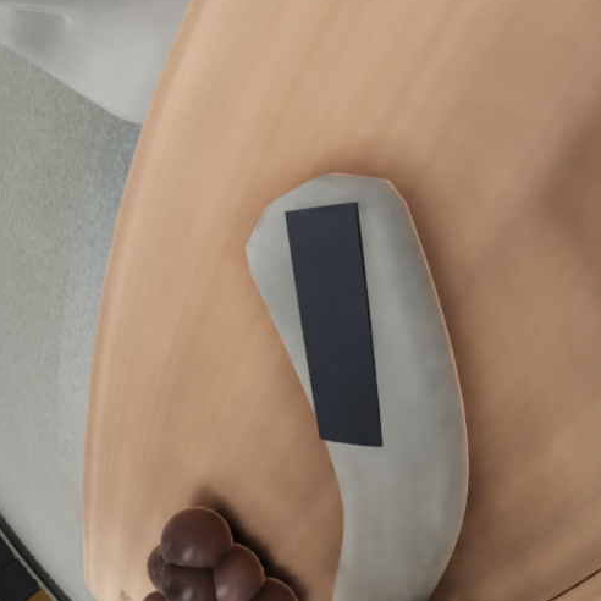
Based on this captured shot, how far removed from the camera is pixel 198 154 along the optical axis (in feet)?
0.302

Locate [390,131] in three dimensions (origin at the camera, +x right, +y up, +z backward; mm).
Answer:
(15, 29, -70)

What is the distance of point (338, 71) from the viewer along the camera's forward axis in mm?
72

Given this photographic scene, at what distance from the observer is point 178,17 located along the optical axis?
1.039 ft

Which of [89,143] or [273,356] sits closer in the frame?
[273,356]

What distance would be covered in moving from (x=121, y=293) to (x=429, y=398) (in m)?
0.090

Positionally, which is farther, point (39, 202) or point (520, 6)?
point (39, 202)

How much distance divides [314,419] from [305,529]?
37 mm

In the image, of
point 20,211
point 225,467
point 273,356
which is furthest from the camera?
point 20,211

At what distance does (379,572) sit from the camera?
7.8cm

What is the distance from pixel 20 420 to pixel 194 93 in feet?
5.986

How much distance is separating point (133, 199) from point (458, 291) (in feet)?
0.267

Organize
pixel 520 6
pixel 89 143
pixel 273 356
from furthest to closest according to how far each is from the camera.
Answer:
1. pixel 89 143
2. pixel 273 356
3. pixel 520 6

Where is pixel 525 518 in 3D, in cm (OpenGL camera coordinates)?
(4.6, -4.4, -7.4)

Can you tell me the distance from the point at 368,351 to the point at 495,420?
0.096ft

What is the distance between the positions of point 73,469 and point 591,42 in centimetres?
160.5

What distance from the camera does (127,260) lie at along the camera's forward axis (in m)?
0.113

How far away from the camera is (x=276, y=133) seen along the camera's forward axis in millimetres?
81

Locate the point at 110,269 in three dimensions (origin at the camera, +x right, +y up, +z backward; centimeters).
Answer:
(-5.4, 0.9, -11.8)

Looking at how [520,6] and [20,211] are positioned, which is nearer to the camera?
[520,6]

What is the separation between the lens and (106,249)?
0.845 meters

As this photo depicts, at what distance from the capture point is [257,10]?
7.6cm

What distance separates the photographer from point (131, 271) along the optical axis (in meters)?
0.114
